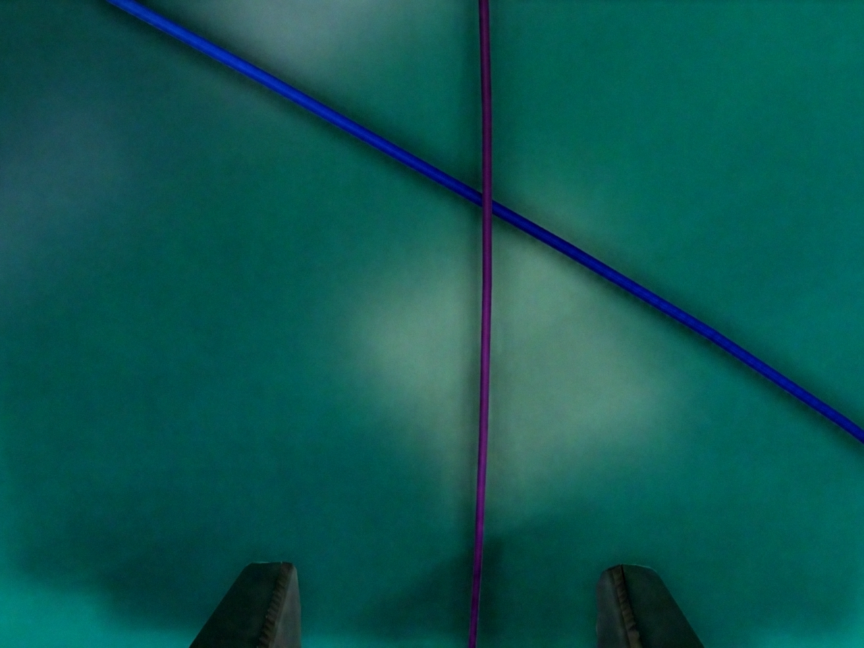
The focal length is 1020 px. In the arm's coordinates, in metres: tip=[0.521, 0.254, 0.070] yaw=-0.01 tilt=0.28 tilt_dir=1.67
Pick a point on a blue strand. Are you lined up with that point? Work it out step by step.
Blue strand: pixel (239, 65)
Where the gripper would land: (452, 510)
Gap right in the image ≈ -0.023 m
Gap up in the image ≈ 0.051 m
Image right, in the arm's axes = (cos(yaw), sin(yaw)) = (cos(-0.01), sin(-0.01)) = (1.000, -0.010)
Image up, in the arm's axes = (-sin(yaw), cos(yaw)) = (0.010, 1.000)
Move = gap right * image right + gap up * image up = -0.023 * (1.000, -0.010) + 0.051 * (0.010, 1.000) = (-0.022, 0.051) m
New position = tip + move = (0.521, 0.254) + (-0.022, 0.051) = (0.499, 0.305) m
Distance to move = sqrt((-0.022)^2 + 0.051^2) = 0.056 m
Lined up (within 0.02 m)? 0.056 >= 0.02, so no
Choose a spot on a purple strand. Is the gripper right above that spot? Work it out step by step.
Purple strand: pixel (484, 7)
Where the gripper would land: (452, 510)
Gap right in the image ≈ 0.001 m
Gap up in the image ≈ 0.057 m
Image right, in the arm's axes = (cos(yaw), sin(yaw)) = (cos(-0.01), sin(-0.01)) = (1.000, -0.010)
Image up, in the arm's axes = (-sin(yaw), cos(yaw)) = (0.010, 1.000)
Move = gap right * image right + gap up * image up = 0.001 * (1.000, -0.010) + 0.057 * (0.010, 1.000) = (0.002, 0.057) m
New position = tip + move = (0.521, 0.254) + (0.002, 0.057) = (0.523, 0.311) m
Distance to move = sqrt(0.002^2 + 0.057^2) = 0.057 m
Lined up (within 0.02 m)? 0.057 >= 0.02, so no
